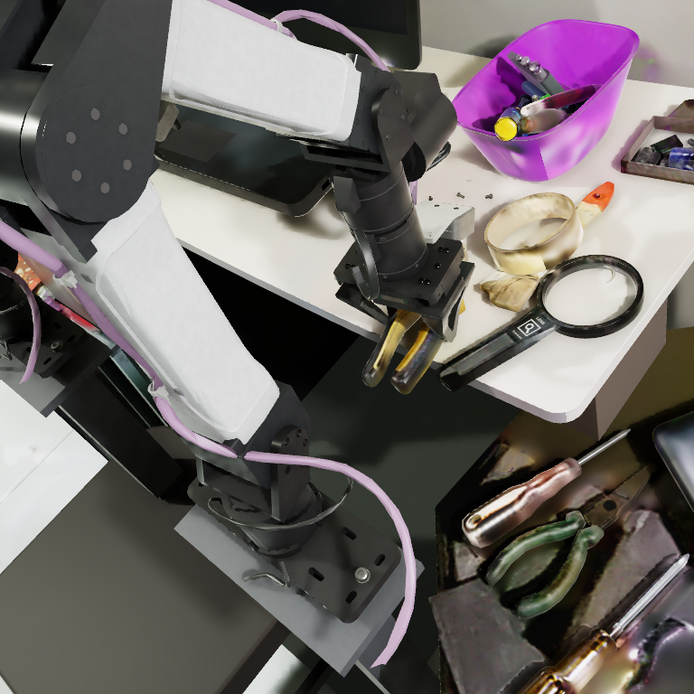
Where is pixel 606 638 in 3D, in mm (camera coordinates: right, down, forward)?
(209, 235, 609)

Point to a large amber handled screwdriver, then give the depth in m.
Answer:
[582, 655], 0.605 m

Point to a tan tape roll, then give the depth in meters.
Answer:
(493,238), 0.771 meters

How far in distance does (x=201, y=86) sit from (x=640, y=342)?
1.633ft

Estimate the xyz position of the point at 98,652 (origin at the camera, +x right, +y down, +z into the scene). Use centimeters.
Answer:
(-33.5, 41.4, 102.1)

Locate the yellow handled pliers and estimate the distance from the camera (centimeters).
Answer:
(402,380), 67.5 centimeters

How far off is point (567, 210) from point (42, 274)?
38.55 inches

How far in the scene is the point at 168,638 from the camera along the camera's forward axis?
100.4cm

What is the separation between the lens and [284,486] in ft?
1.748

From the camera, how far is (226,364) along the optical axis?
1.560 ft

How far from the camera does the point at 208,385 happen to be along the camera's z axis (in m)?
0.467

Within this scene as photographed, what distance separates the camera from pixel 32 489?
1.828m

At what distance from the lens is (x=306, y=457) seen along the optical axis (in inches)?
19.75

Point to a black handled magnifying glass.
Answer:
[578,294]

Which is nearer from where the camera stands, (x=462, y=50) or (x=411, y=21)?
(x=411, y=21)

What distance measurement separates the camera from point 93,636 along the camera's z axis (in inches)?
40.89

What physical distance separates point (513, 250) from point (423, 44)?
58.2 centimetres

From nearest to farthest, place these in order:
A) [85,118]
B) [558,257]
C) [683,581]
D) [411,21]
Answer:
[85,118] < [683,581] < [558,257] < [411,21]

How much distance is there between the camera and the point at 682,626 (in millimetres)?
623

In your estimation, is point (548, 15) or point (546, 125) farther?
point (548, 15)

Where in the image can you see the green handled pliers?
[605,512]

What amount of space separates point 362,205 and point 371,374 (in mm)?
176
